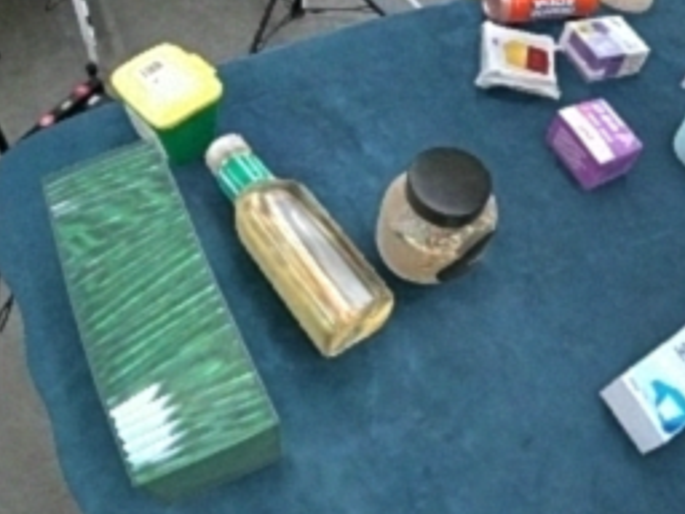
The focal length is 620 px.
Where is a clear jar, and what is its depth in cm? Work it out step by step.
Pixel: (413, 261)
Edge pixels: (377, 217), (486, 247)
Size in the image = sqrt((486 - 377)^2 + (247 - 217)^2) = 113 px
True size: about 8.6 cm
Depth = focal length * true size / size in the image = 620 * 8.6 / 113 = 47.2 cm
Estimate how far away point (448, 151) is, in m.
0.466
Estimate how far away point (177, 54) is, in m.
0.510
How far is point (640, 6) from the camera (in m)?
0.775
